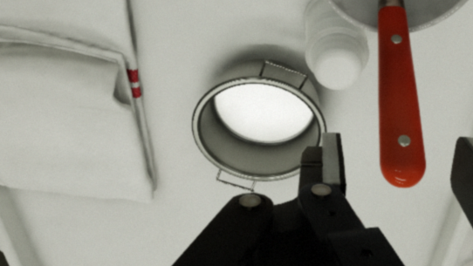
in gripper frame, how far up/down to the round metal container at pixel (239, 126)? Down: 3.1 in.
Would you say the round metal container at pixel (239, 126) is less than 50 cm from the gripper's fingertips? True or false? True.
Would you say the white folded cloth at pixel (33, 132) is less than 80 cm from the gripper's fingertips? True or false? True.
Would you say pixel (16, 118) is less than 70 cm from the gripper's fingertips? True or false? True.
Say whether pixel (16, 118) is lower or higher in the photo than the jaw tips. Higher.
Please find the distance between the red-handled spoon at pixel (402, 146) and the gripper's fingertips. About 0.5 in.
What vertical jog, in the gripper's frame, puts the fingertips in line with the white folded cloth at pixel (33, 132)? Down: 3.1 in.
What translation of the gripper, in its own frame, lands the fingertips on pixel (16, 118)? Left: 10.4 in, down: 2.6 in, forward: 7.3 in.
